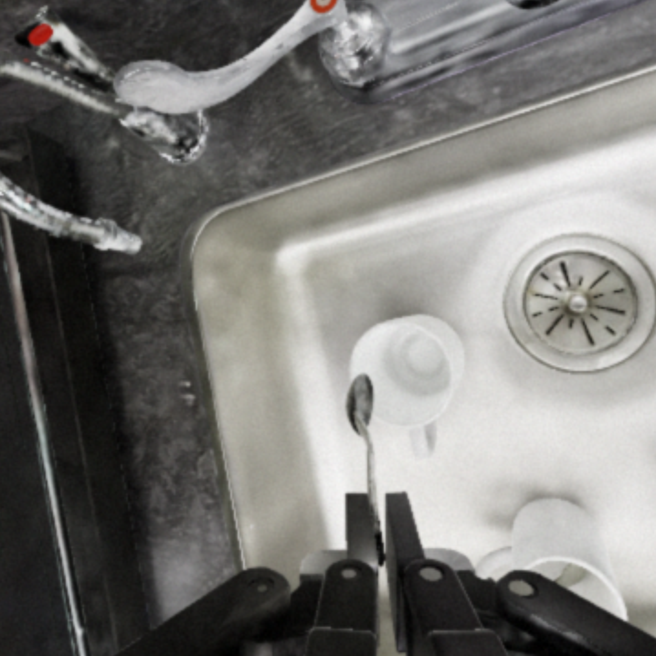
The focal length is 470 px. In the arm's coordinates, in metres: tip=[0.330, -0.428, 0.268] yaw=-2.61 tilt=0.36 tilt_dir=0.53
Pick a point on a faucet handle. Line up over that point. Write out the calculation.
Faucet handle: pixel (158, 94)
Going straight down, the gripper lands at: (468, 367)
Error right in the picture ≈ -0.121 m
Error up in the picture ≈ 0.166 m
Picture right, in the arm's axes = (cos(yaw), sin(yaw)) = (cos(-2.61), sin(-2.61)) = (-0.862, -0.507)
Picture up, in the arm's axes = (-sin(yaw), cos(yaw)) = (0.507, -0.862)
Move = error right × picture right + error up × picture up = -0.121 × (-0.862, -0.507) + 0.166 × (0.507, -0.862) = (0.188, -0.082) m
Goal = tip + move = (0.330, -0.428) + (0.188, -0.082) = (0.518, -0.510) m
Distance to move = √(0.188² + (-0.082)²) = 0.205 m
Lined up before moving (within 0.02 m)? 0.205 ≥ 0.02, so no
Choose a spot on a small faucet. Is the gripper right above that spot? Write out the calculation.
Small faucet: pixel (190, 130)
Going straight down, the gripper lands at: (468, 367)
Error right in the picture ≈ -0.167 m
Error up in the picture ≈ 0.178 m
Picture right, in the arm's axes = (cos(yaw), sin(yaw)) = (cos(-2.61), sin(-2.61)) = (-0.862, -0.507)
Picture up, in the arm's axes = (-sin(yaw), cos(yaw)) = (0.507, -0.862)
Move = error right × picture right + error up × picture up = -0.167 × (-0.862, -0.507) + 0.178 × (0.507, -0.862) = (0.234, -0.069) m
Goal = tip + move = (0.330, -0.428) + (0.234, -0.069) = (0.564, -0.497) m
Distance to move = √(0.234² + (-0.069)²) = 0.244 m
Lined up (within 0.02 m)? 0.244 ≥ 0.02, so no
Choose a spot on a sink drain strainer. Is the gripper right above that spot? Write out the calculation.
Sink drain strainer: pixel (565, 304)
Going straight down, the gripper lands at: (468, 367)
Error right in the picture ≈ 0.080 m
Error up in the picture ≈ 0.056 m
Picture right, in the arm's axes = (cos(yaw), sin(yaw)) = (cos(-2.61), sin(-2.61)) = (-0.862, -0.507)
Picture up, in the arm's axes = (-sin(yaw), cos(yaw)) = (0.507, -0.862)
Move = error right × picture right + error up × picture up = 0.080 × (-0.862, -0.507) + 0.056 × (0.507, -0.862) = (-0.041, -0.089) m
Goal = tip + move = (0.330, -0.428) + (-0.041, -0.089) = (0.289, -0.517) m
Distance to move = √((-0.041)² + (-0.089)²) = 0.098 m
Lined up (within 0.02 m)? 0.098 ≥ 0.02, so no
